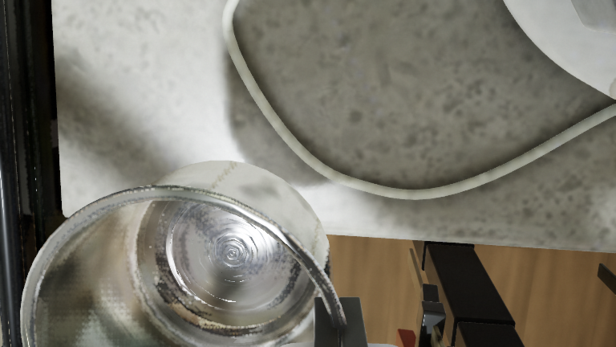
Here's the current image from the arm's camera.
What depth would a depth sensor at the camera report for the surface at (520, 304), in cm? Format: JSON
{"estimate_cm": 138.7}
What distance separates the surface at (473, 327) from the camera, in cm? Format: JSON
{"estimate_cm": 73.7}
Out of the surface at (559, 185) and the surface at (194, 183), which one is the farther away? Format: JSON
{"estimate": "surface at (559, 185)"}
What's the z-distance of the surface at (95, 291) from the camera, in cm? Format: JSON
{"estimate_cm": 23.8}
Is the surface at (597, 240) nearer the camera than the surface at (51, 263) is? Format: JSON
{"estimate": false}
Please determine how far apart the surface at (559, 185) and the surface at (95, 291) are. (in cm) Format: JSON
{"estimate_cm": 27.6}
